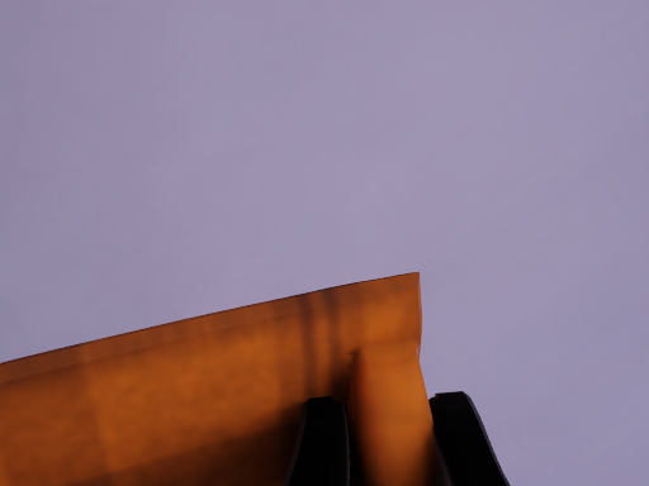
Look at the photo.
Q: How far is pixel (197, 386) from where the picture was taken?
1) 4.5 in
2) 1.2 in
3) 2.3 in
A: 1
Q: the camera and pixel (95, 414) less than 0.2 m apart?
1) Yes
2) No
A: 1
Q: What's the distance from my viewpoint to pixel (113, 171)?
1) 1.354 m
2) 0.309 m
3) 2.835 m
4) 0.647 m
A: 4
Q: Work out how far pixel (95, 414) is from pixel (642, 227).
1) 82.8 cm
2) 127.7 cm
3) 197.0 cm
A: 1
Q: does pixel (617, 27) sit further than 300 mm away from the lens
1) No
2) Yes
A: 2
